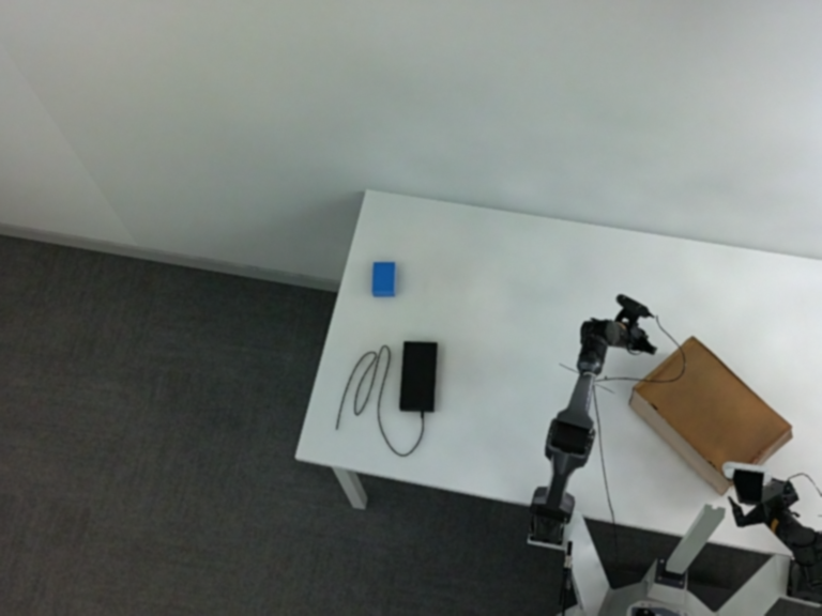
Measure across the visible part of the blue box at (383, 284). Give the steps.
Real size ≈ 9.6 cm
Edges: (383, 262), (383, 297)
Size in the image = 297 - 262 = 35 px
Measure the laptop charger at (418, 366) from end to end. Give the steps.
Real size ≈ 19.1 cm
Edges: (416, 411), (420, 341)
Size in the image = √((420 - 416)² + (411 - 341)²) = 70 px
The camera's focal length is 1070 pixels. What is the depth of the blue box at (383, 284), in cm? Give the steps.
Depth = focal length · real size / size in the image = 1070 · 9.6 / 35 = 293.5 cm
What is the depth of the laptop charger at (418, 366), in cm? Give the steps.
Depth = focal length · real size / size in the image = 1070 · 19.1 / 70 = 292.0 cm
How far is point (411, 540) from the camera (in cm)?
337.5
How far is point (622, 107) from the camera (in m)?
2.43
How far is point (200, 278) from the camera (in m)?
3.81
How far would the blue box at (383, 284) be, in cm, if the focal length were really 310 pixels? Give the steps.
Depth = focal length · real size / size in the image = 310 · 9.6 / 35 = 85.0 cm
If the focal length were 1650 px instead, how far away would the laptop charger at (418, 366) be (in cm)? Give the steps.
Depth = focal length · real size / size in the image = 1650 · 19.1 / 70 = 450.2 cm
